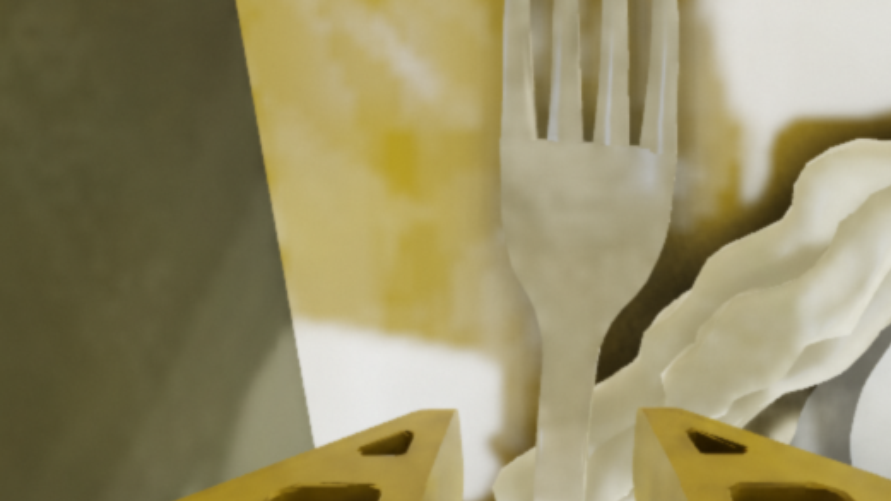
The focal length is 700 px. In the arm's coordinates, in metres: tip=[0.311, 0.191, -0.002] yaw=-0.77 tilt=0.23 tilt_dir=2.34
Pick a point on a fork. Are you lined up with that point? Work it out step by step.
Fork: at (602, 243)
Where the gripper would land: (558, 401)
Offset right in the picture ≈ 0.004 m
Offset up in the picture ≈ 0.020 m
Picture right, in the arm's axes = (cos(yaw), sin(yaw)) = (cos(-0.77), sin(-0.77)) = (0.718, -0.696)
Picture up, in the arm's axes = (-sin(yaw), cos(yaw)) = (0.696, 0.718)
Move = offset right * picture right + offset up * picture up = 0.004 * (0.718, -0.696) + 0.020 * (0.696, 0.718) = (0.017, 0.012) m
Goal = tip + move = (0.311, 0.191) + (0.017, 0.012) = (0.328, 0.203) m
Length of the move = sqrt(0.017^2 + 0.012^2) = 0.021 m
Lined up (within 0.02 m)? 0.021 >= 0.02, so no
